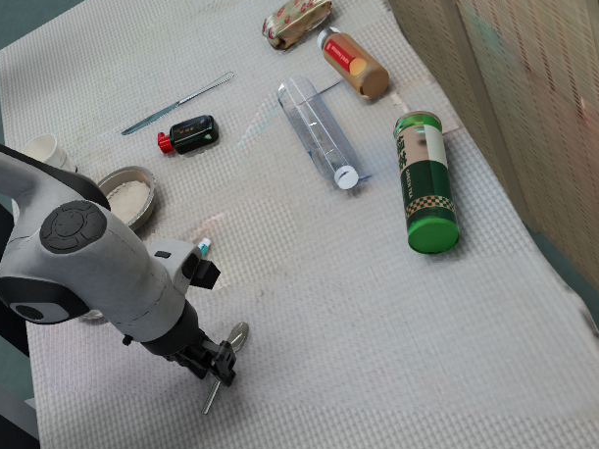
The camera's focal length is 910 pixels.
### Verify: the green can @ 417,137 has smaller depth from the camera than the metal bowl @ 107,187. Reply YES or NO.
YES

### What depth would a depth sensor at the camera report for the silver metal knife @ 151,118? Use m.
about 1.59 meters

### Compute the depth of the black bottle @ 199,132 in camera coordinates. Use m.
about 1.46 meters

